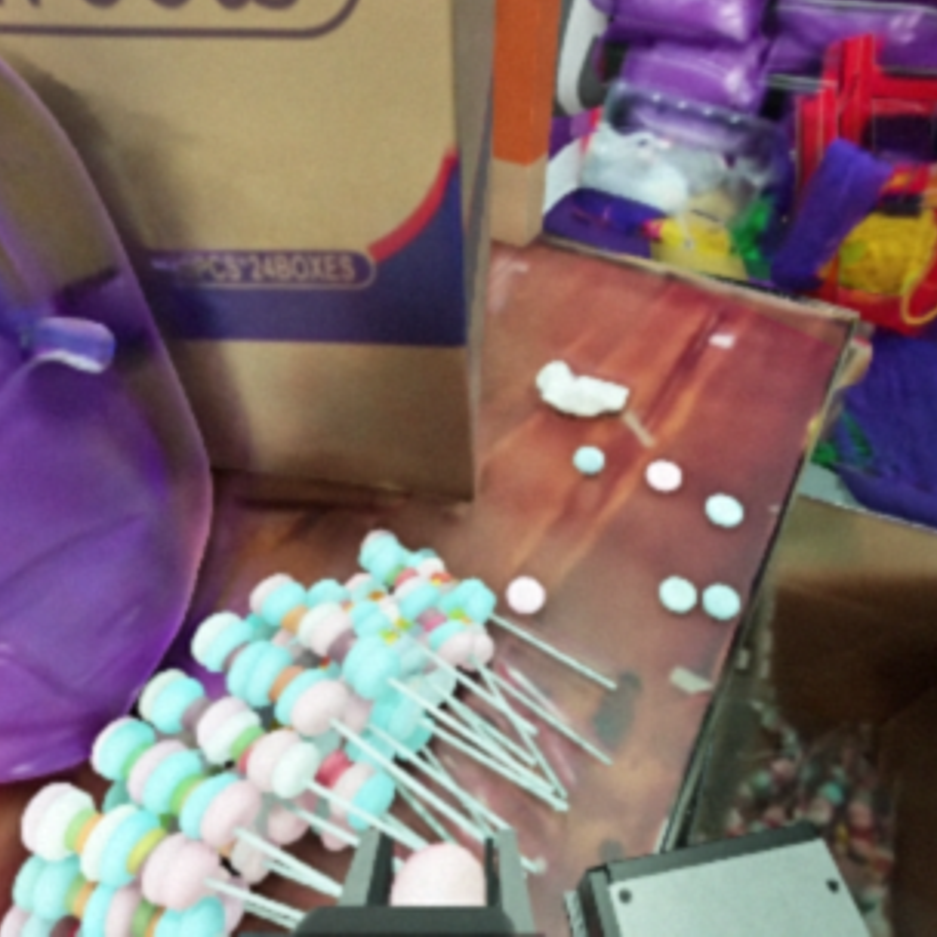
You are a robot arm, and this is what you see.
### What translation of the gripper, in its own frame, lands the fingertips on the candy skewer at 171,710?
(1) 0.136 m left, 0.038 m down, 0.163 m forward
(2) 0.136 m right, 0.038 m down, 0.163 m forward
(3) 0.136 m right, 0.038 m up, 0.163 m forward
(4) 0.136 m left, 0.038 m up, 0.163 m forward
(1)

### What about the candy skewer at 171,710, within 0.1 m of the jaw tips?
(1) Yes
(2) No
(2)

